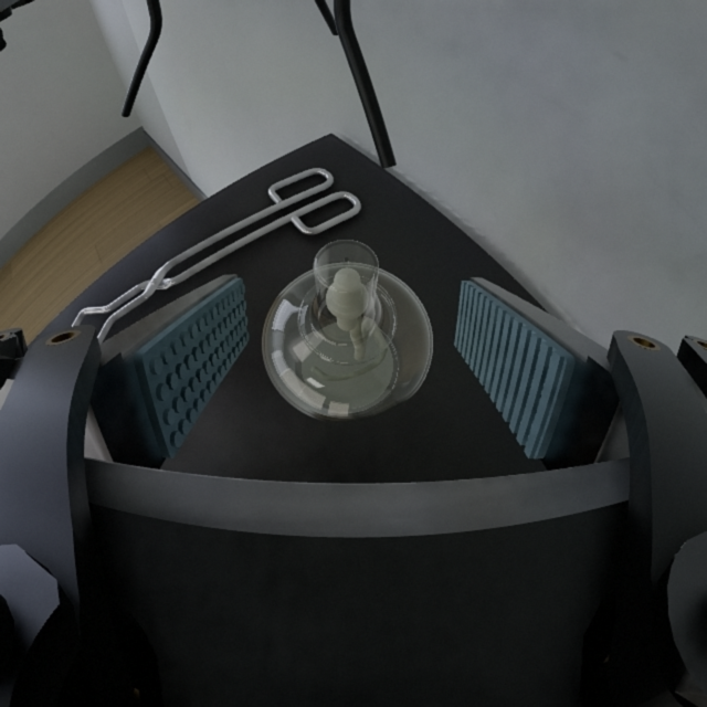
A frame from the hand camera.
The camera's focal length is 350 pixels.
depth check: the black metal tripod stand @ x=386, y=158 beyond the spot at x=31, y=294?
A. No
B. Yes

A

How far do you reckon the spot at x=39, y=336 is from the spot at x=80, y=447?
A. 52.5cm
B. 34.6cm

B

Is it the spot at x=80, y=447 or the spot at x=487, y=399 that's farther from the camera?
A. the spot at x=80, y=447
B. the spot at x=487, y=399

B

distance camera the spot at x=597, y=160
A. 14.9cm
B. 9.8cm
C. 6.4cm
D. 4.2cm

A

